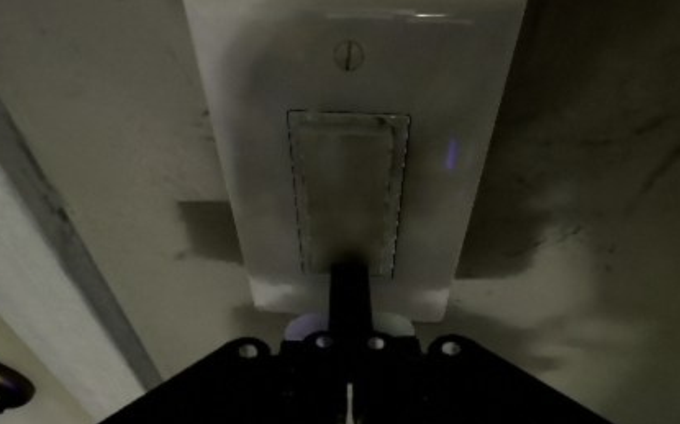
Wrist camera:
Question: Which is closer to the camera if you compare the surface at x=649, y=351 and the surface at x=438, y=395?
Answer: The surface at x=438, y=395, it seems.

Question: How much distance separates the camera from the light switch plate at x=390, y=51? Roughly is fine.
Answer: Approximately 0.10 m.

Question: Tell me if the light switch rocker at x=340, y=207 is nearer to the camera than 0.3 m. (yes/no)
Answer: yes

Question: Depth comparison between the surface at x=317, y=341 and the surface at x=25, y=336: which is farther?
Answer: The surface at x=25, y=336 is further away.

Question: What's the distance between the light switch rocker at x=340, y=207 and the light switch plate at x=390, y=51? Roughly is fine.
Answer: My estimate is 0.05 m.

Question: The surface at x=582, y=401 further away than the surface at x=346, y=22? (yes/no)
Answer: yes

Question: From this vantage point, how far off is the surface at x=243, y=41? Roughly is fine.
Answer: Around 0.10 m.

